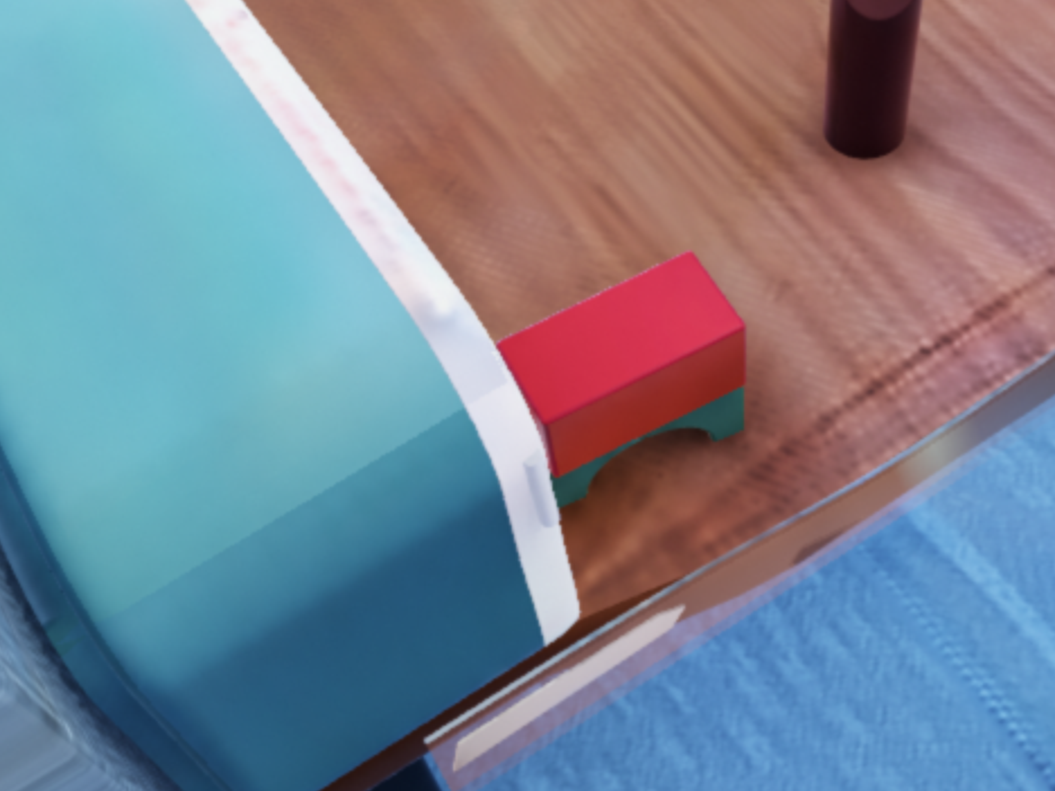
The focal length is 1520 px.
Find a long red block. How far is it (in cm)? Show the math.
Position in the image: (616, 363)
Edge pixels: (597, 294), (661, 425)
Apparent size = √((661 − 597)² + (425 − 294)²) = 146 px
True size ≈ 4.0 cm
Depth = focal length × true size / apparent size = 1520 × 4.0 / 146 = 41.6 cm
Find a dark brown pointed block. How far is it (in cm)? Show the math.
Position in the image: (862, 86)
Edge pixels: (827, 48), (915, 54)
Apparent size = √((915 − 827)² + (54 − 48)²) = 88 px
True size ≈ 2.6 cm
Depth = focal length × true size / apparent size = 1520 × 2.6 / 88 = 44.9 cm
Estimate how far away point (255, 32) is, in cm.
35.2
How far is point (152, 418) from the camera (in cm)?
29.9
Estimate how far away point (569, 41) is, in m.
0.55
